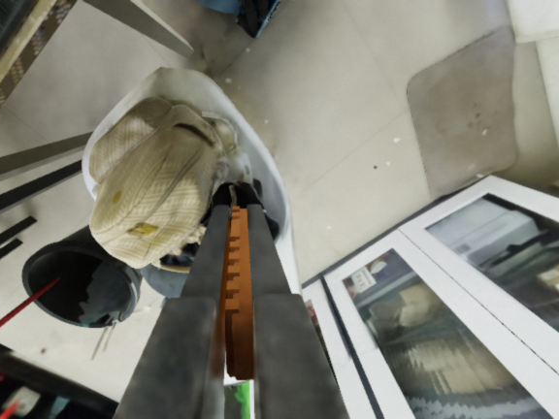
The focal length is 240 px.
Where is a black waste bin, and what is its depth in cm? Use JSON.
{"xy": [110, 281], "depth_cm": 116.2}
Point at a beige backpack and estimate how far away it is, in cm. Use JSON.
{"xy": [148, 199], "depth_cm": 37.0}
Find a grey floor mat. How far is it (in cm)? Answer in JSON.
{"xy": [443, 100], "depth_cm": 97.8}
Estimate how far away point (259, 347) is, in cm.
2.6
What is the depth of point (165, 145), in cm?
41.9
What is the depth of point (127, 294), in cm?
107.6
